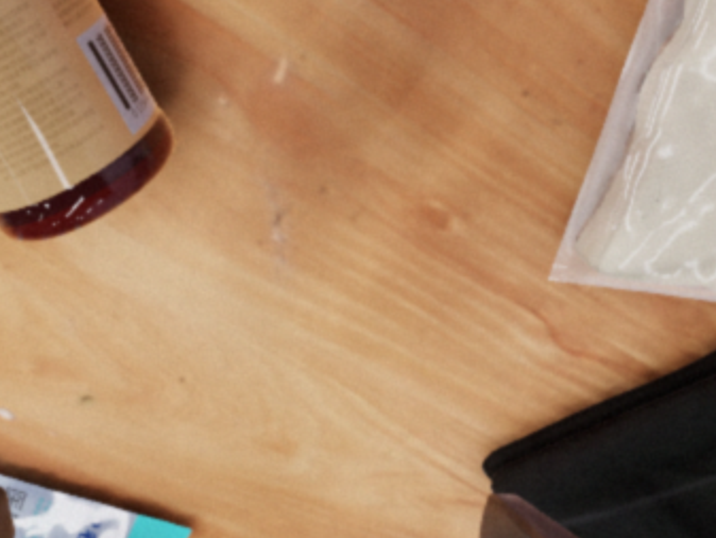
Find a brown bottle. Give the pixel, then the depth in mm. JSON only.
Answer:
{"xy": [7, 71], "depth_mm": 158}

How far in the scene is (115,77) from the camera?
0.17 m

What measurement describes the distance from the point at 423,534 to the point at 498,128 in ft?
0.48

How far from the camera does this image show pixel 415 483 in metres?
0.28

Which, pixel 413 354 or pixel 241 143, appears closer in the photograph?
pixel 241 143

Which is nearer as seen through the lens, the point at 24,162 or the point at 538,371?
the point at 24,162

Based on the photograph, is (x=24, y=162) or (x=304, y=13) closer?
(x=24, y=162)

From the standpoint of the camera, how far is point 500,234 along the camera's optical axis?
235 mm

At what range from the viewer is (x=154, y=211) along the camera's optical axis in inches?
8.76

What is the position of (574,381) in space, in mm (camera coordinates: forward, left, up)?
(263, -66, -34)

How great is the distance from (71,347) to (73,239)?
3.6 cm

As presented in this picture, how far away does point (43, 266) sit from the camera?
228 mm

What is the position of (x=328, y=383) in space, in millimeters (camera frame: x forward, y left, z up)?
(256, 9, -35)

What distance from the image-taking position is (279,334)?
0.806ft

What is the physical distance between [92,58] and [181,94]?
0.132 feet

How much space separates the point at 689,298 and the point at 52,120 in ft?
0.60

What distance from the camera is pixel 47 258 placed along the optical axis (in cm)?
22.7

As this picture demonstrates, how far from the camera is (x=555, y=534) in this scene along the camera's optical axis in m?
0.12
